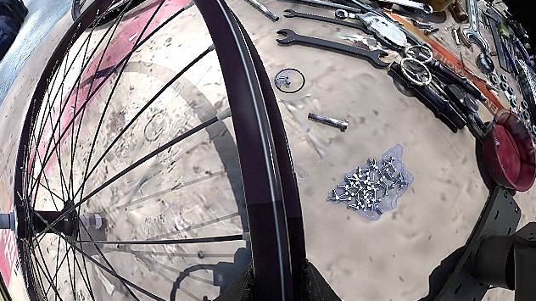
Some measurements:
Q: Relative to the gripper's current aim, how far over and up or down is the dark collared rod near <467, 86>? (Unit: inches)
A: right: 10.5; up: 4.0
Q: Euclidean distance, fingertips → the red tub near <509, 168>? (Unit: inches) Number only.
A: 14.8
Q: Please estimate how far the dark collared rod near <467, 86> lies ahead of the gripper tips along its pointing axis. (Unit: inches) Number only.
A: 8.1
